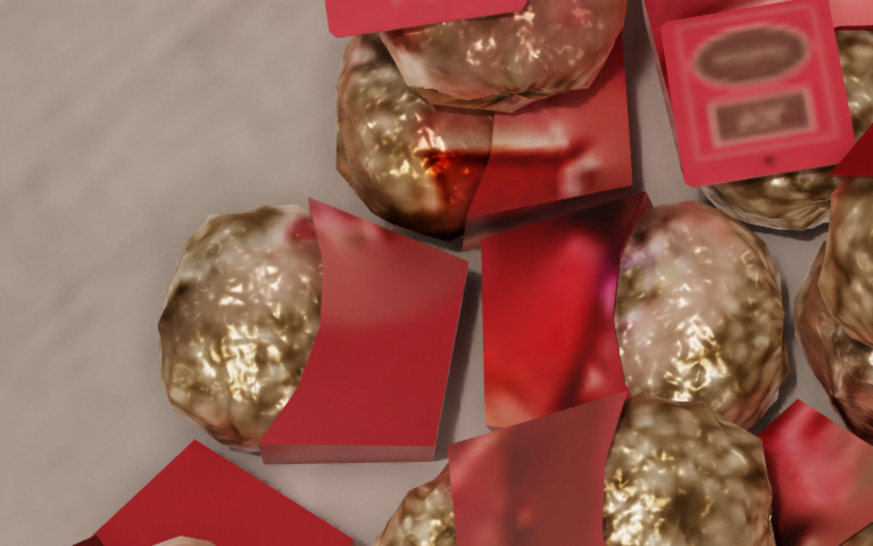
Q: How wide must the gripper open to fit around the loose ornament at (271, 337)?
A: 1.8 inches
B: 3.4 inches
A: B
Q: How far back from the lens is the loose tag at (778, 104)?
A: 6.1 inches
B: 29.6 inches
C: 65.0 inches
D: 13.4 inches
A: B
